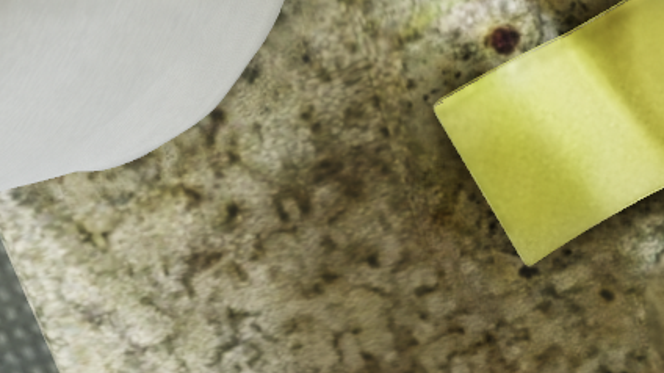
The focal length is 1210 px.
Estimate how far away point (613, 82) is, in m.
0.437
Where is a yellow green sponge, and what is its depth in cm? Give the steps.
Pixel: (652, 69)
Edges: (573, 28), (659, 189)
Size in pixels = √((659 − 573)² + (189 − 28)²) = 183 px
True size ≈ 6.7 cm
Distance = focal length × true size / size in pixels = 1210 × 6.7 / 183 = 44.3 cm
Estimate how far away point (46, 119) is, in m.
0.257
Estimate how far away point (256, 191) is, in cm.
47.4
